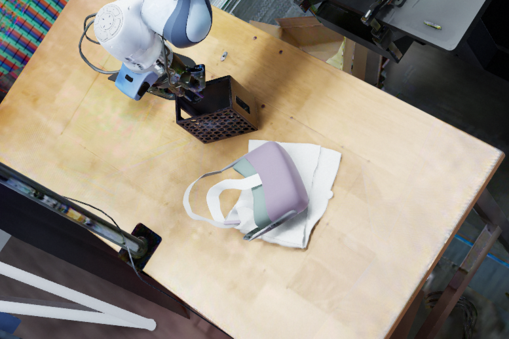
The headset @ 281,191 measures 0.7ft across.
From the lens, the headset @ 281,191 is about 7.2ft away.
